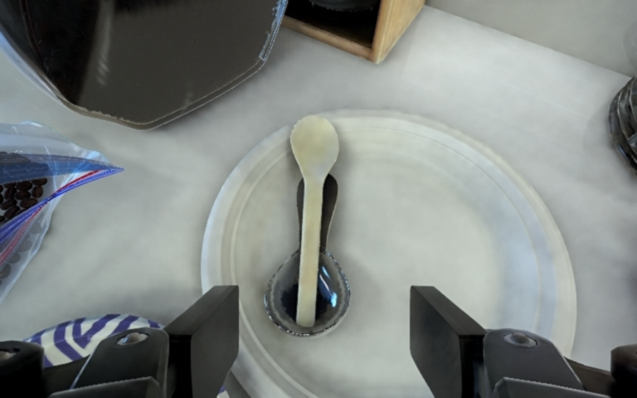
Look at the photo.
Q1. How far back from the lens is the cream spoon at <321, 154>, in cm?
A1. 24.5 centimeters

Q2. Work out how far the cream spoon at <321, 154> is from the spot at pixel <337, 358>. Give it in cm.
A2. 13.5 centimeters

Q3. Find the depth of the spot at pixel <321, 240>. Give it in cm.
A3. 21.1 centimeters

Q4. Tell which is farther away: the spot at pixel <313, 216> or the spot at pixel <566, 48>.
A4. The spot at pixel <566, 48>

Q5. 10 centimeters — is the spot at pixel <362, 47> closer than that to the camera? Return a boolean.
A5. False

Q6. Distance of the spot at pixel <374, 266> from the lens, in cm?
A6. 21.9 centimeters

